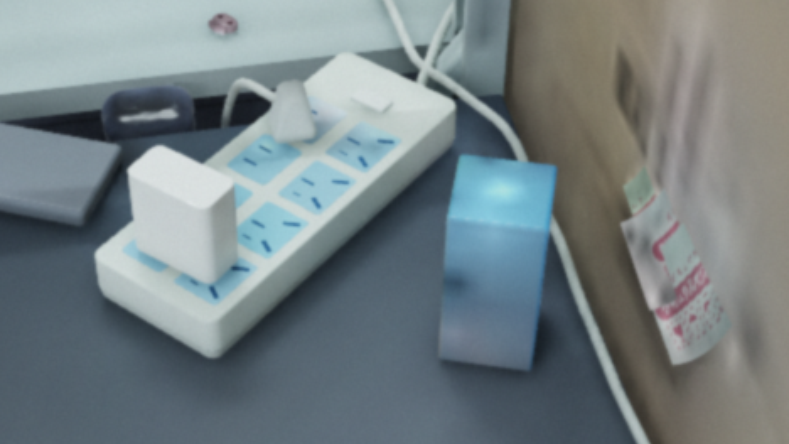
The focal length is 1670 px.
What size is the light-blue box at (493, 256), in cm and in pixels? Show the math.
Real span ≈ 11.4 cm
Opposite edges: (480, 364), (506, 160)
Span in the image = √((506 - 480)² + (364 - 160)²) = 206 px
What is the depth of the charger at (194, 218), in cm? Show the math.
Real span ≈ 6.5 cm
Opposite edges: (130, 186), (237, 240)
Span in the image = √((237 - 130)² + (240 - 186)²) = 120 px
Depth = focal length × real span / span in the image = 1670 × 6.5 / 120 = 90.5 cm
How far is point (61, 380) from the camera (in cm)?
90.3
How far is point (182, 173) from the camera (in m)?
0.885
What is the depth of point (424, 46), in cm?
111.3
